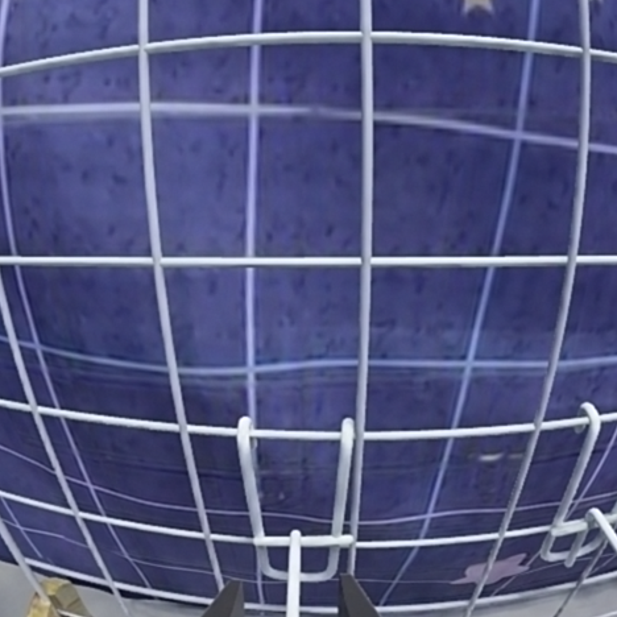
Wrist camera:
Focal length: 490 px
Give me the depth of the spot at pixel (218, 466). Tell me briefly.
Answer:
Somewhere near 23.6 cm.
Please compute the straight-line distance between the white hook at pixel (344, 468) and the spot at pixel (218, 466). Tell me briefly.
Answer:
12.5 cm or so.
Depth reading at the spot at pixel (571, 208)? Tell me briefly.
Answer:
Estimated at 18.3 cm.
